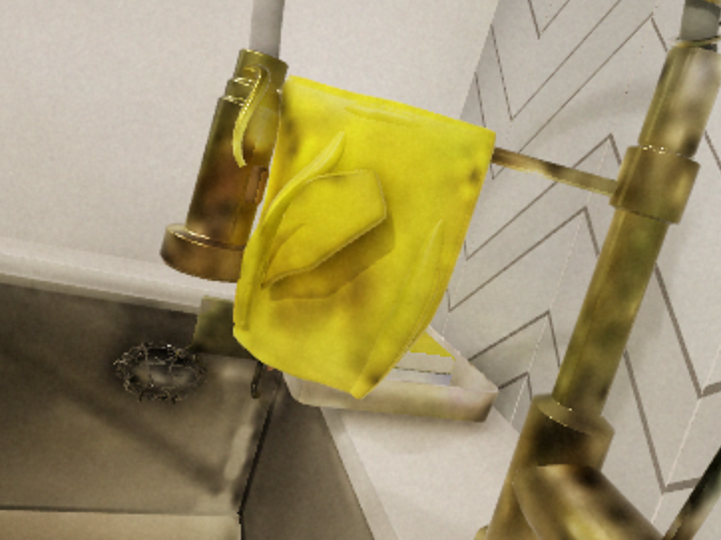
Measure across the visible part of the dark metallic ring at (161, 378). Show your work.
True size ~ 4.8 cm
Endpoints: (161, 347), (161, 400)
Size in the image = 400 - 347 = 53 px
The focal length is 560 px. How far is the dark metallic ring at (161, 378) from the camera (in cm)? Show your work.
Distance from the camera = focal length * true size / size in the image = 560 * 4.8 / 53 = 50.7 cm
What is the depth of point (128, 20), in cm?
52.8
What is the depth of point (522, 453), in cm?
27.5
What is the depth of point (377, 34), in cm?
62.3
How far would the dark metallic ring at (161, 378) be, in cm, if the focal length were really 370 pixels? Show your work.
Distance from the camera = focal length * true size / size in the image = 370 * 4.8 / 53 = 33.5 cm
